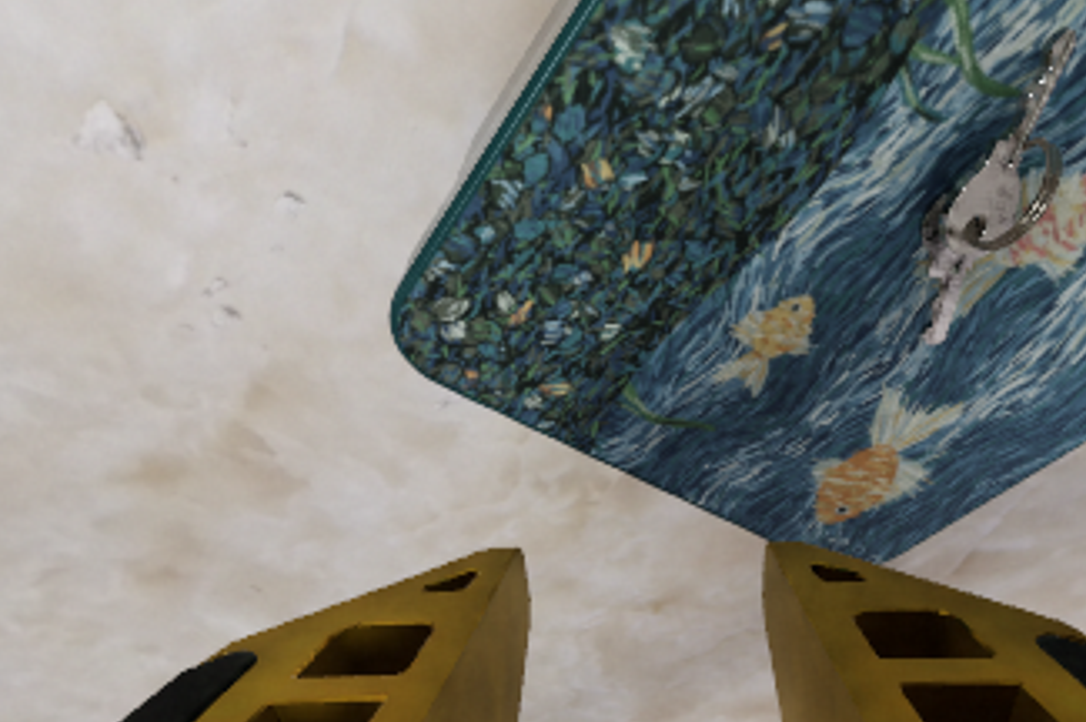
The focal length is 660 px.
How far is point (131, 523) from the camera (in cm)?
25.5
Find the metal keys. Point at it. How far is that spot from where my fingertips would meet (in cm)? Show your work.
Where the fingertips would meet: pixel (638, 575), depth ≈ 9.5 cm
Metal keys: pixel (947, 225), depth ≈ 9.1 cm
Ahead = object depth - fingertip depth = 9.1 - 9.5 = -0.4 cm
Right of the fingertips ≈ 4.3 cm
Down from the fingertips ≈ -5.0 cm
Total distance = sqrt(ahead^2 + right^2 + down^2) = sqrt((-0.4)^2 + 4.3^2 + (-5.0)^2) = 6.6 cm
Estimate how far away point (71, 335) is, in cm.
20.0
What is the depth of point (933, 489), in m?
0.14
